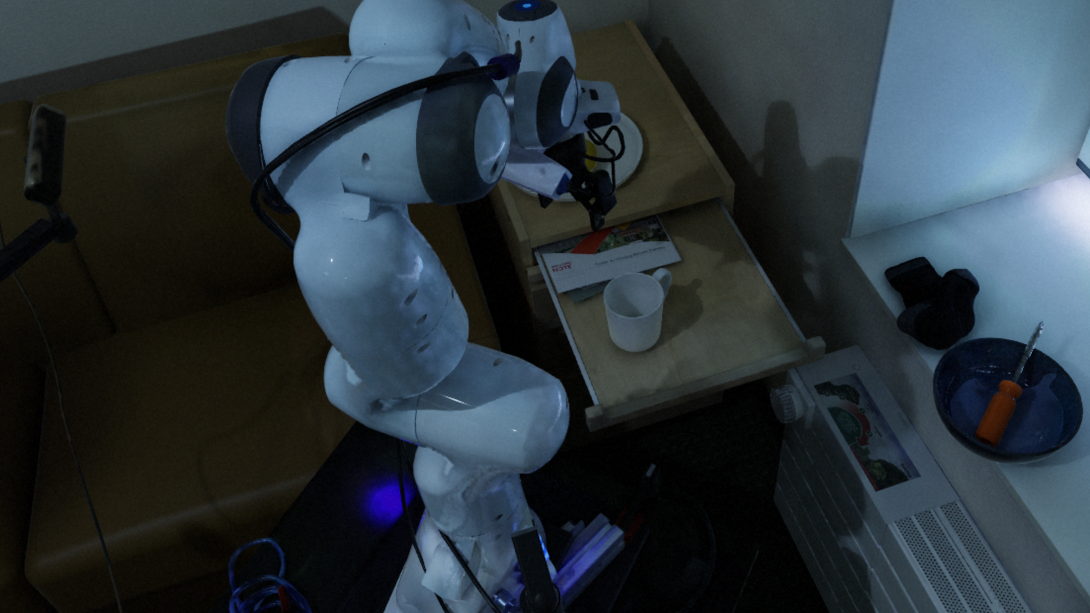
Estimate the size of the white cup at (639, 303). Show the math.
Physical size ≈ 11.8 cm
Opposite edges: (635, 272), (646, 348)
Apparent size = √((646 − 635)² + (348 − 272)²) = 77 px
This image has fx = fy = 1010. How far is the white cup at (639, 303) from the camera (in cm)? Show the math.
Distance = focal length × physical size ÷ apparent size = 1010 × 11.8 ÷ 77 = 154.8 cm
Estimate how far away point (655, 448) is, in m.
2.228
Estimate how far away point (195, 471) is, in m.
1.739
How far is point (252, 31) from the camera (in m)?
2.089
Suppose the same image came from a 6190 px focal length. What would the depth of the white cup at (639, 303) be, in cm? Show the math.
Distance = focal length × physical size ÷ apparent size = 6190 × 11.8 ÷ 77 = 948.6 cm
